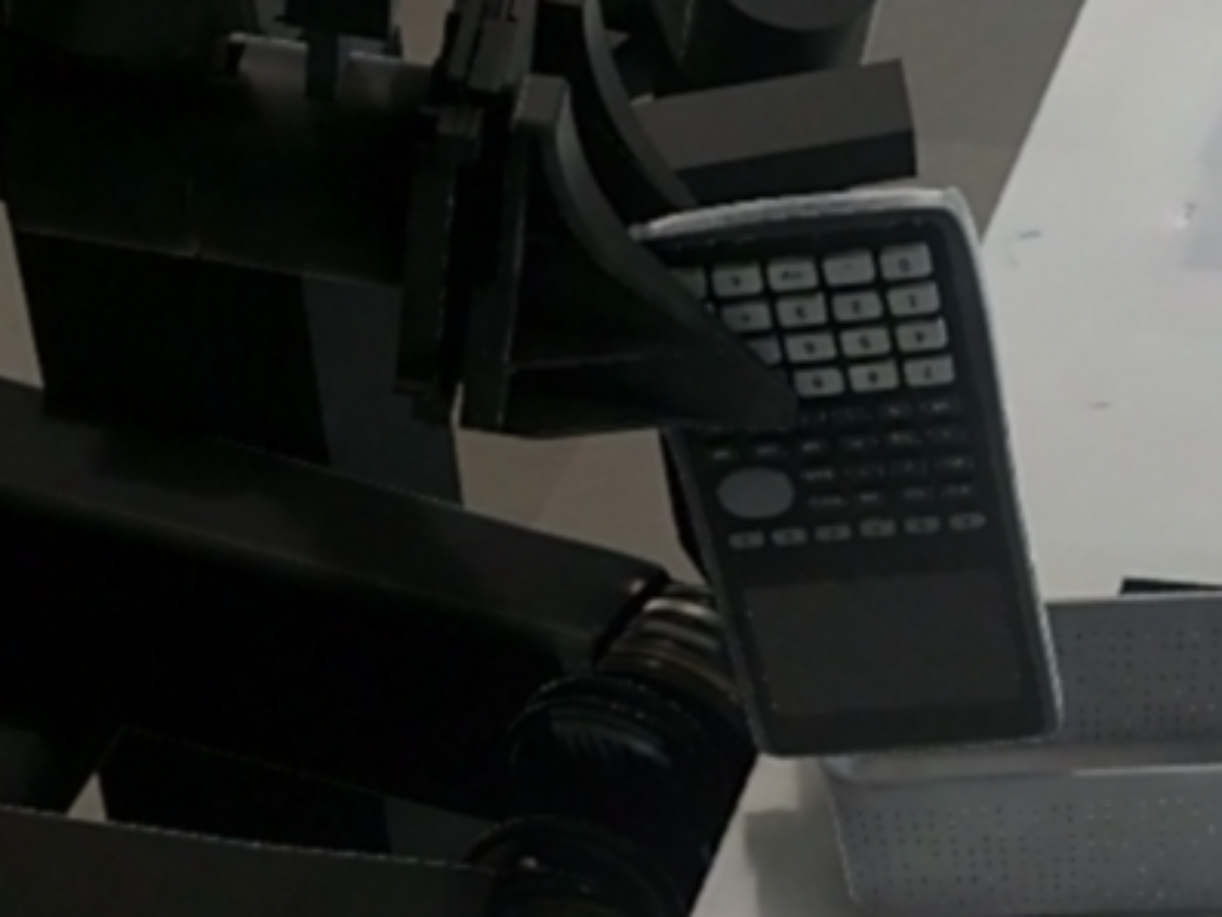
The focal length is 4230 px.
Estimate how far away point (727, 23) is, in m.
1.26
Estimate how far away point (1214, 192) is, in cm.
165.9
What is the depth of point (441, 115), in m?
1.02
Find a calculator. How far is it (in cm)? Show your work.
Position in the image: (860, 558)
Edges: (689, 510), (1012, 447)
Apparent span = sqrt((1012 - 689)**2 + (510 - 447)**2) = 329 px
Actual span ~ 9.0 cm
Distance = focal length * actual span / apparent span = 4230 * 9.0 / 329 = 115.7 cm
